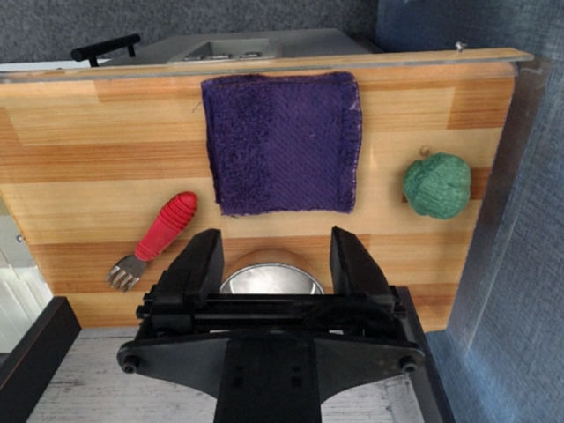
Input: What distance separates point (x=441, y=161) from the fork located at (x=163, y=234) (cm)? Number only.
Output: 22.0
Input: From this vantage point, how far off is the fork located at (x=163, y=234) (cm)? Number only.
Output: 29.4
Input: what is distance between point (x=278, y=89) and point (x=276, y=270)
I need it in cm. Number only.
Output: 16.6
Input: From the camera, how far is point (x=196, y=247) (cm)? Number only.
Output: 15.5
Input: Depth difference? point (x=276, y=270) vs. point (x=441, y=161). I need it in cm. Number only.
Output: 8.7
